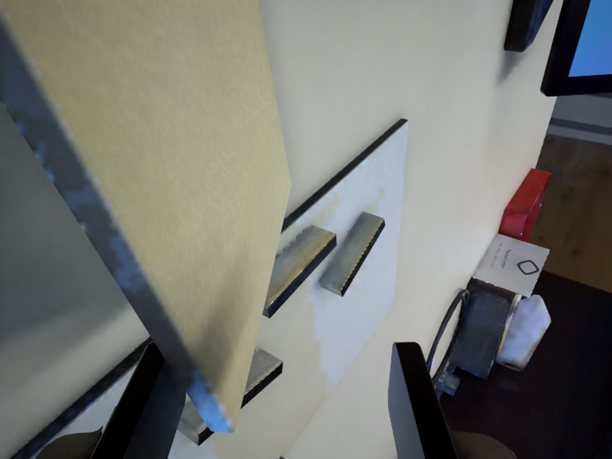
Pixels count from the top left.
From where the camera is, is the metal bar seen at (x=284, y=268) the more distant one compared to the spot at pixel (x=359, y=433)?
Nope
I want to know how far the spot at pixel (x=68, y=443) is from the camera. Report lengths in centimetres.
Roughly 8.6 centimetres
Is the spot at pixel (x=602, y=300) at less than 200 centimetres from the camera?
Yep
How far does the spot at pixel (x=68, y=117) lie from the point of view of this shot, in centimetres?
Roughly 6.2 centimetres
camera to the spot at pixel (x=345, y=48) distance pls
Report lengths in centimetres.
Roughly 22.9 centimetres
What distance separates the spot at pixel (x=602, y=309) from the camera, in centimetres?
Roughly 112.1 centimetres
